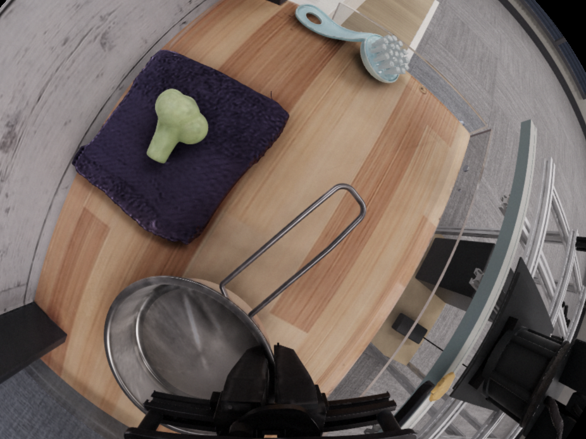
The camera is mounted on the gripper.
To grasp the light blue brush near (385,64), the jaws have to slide right.
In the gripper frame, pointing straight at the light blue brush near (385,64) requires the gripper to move up.
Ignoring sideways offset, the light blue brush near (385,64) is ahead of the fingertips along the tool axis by 0.7 in.
